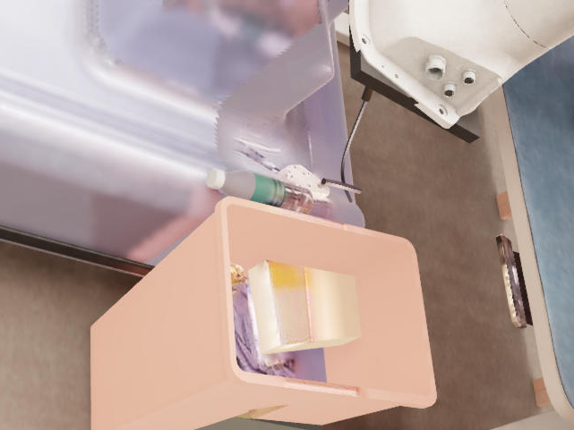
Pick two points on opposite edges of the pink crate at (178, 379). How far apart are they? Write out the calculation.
Real size ≈ 53.9 cm
Edge pixels: (90, 345), (422, 297)
Size in pixels = √((422 - 90)² + (345 - 297)²) = 335 px
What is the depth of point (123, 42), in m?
1.457
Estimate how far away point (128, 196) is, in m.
1.479
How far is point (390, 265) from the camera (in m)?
1.712
